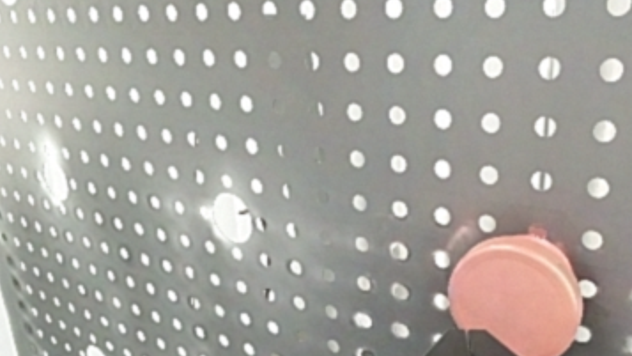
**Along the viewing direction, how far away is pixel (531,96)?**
12.9cm

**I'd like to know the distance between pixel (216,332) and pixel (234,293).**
2.9cm

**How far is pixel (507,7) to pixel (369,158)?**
6.6cm

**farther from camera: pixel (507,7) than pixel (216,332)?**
nope

